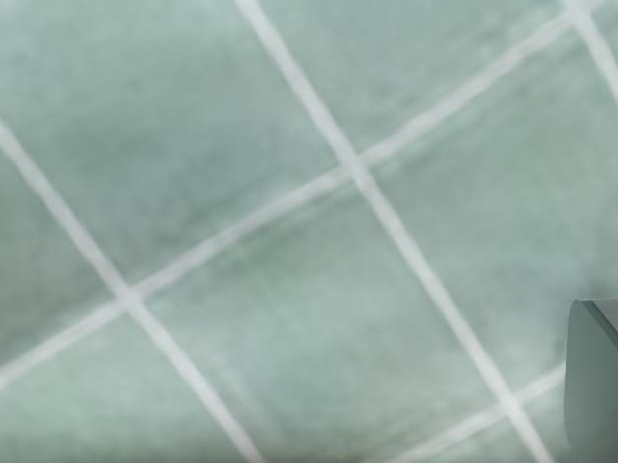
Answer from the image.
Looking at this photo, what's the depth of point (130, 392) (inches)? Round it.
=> approximately 6 in
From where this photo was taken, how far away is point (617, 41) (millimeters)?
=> approximately 154 mm
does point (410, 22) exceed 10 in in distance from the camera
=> no
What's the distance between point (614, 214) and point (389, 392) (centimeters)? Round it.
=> approximately 4 cm
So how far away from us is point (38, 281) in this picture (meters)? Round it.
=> approximately 0.16 m
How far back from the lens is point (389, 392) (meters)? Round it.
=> approximately 0.17 m
